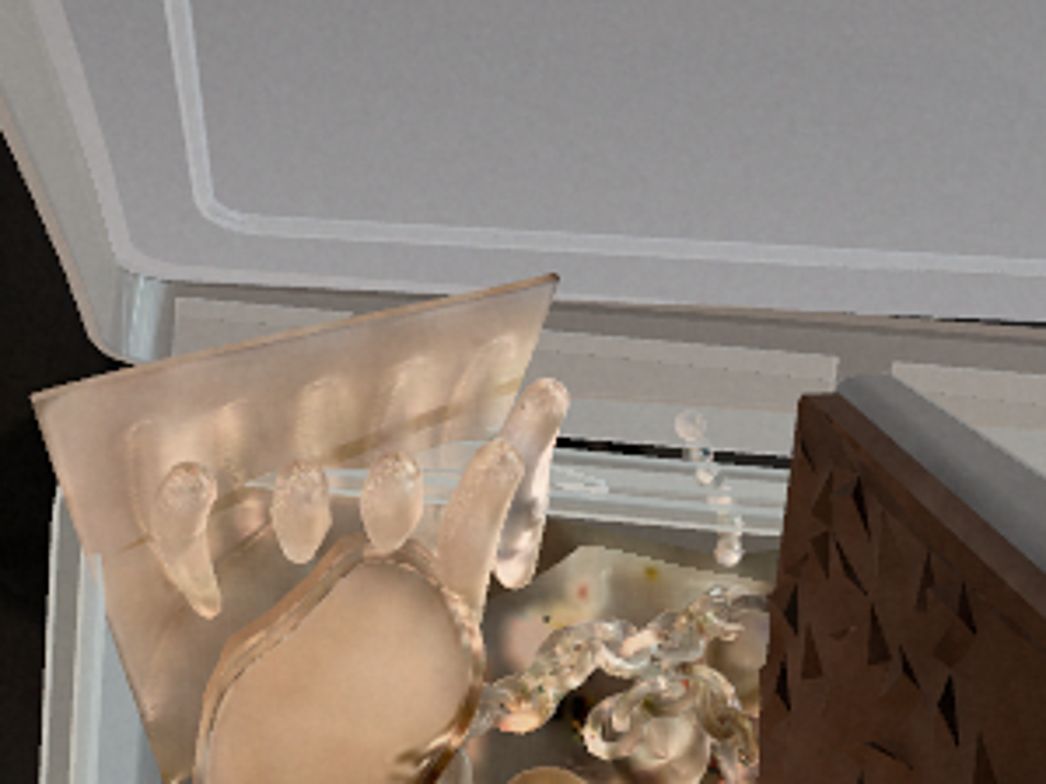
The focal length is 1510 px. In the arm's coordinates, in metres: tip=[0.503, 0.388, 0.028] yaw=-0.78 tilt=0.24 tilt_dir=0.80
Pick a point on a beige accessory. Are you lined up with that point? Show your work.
Beige accessory: pixel (229, 586)
Going straight down, the gripper lands at: (318, 544)
Error right in the picture ≈ -0.008 m
Error up in the picture ≈ -0.005 m
Picture right, in the arm's axes = (cos(yaw), sin(yaw)) = (cos(-0.78), sin(-0.78)) = (0.711, -0.703)
Picture up, in the arm's axes = (-sin(yaw), cos(yaw)) = (0.703, 0.711)
Move = error right · picture right + error up · picture up = -0.008 · (0.711, -0.703) + (-0.005) · (0.703, 0.711) = (-0.009, 0.002) m
Goal = tip + move = (0.503, 0.388) + (-0.009, 0.002) = (0.494, 0.390) m
Length of the move = √((-0.009)² + 0.002²) = 0.009 m
Lined up (within 0.02 m)? 0.009 < 0.02, so yes
